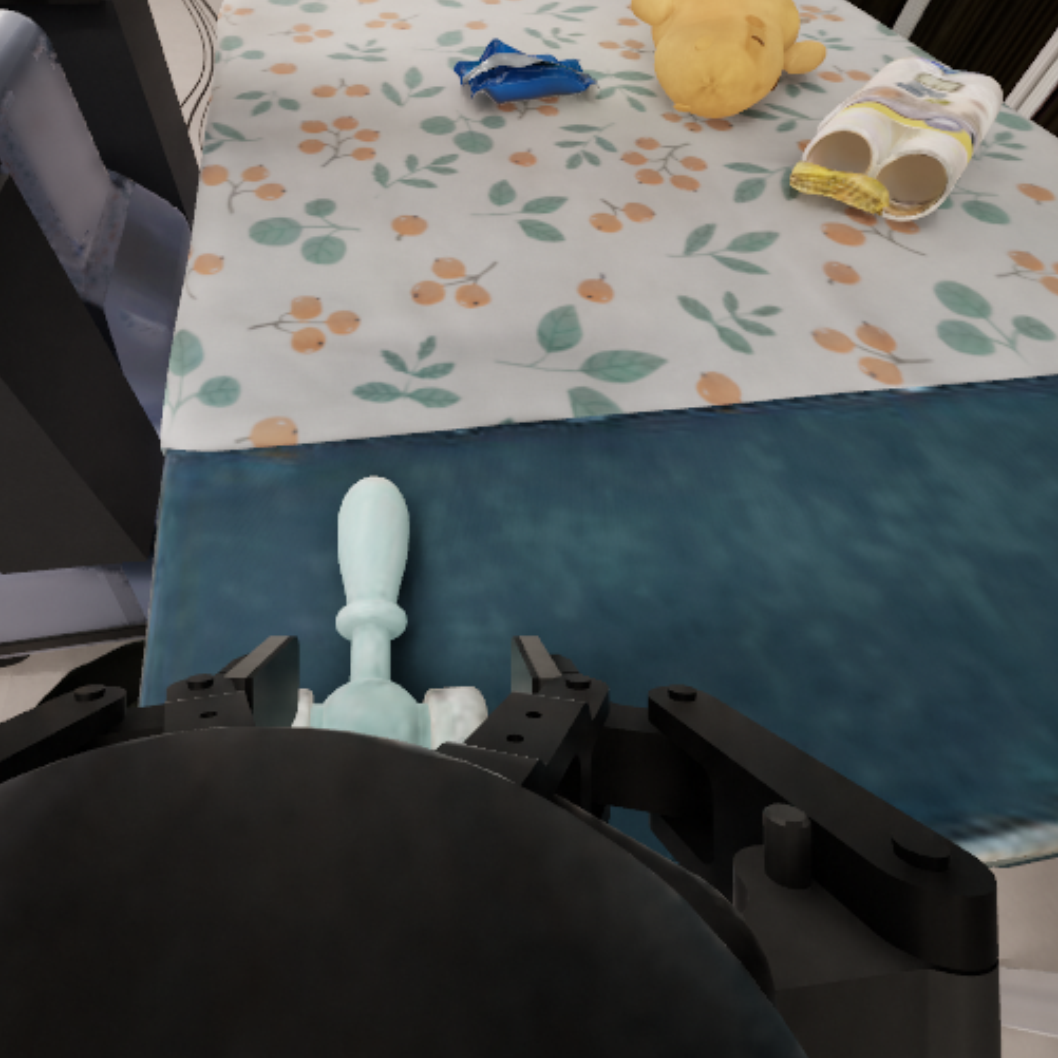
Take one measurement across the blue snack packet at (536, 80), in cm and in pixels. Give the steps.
Real span ≈ 11.0 cm
Endpoints: (459, 61), (582, 92)
Apparent span = √((582 - 459)² + (92 - 61)²) = 127 px
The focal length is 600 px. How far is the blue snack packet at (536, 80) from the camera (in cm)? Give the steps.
Depth = focal length · real span / apparent span = 600 · 11.0 / 127 = 52.0 cm
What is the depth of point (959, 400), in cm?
32.6
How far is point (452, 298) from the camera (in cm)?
36.2
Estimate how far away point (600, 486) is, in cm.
28.5
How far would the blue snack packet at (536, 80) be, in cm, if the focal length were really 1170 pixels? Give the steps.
Depth = focal length · real span / apparent span = 1170 · 11.0 / 127 = 101.3 cm
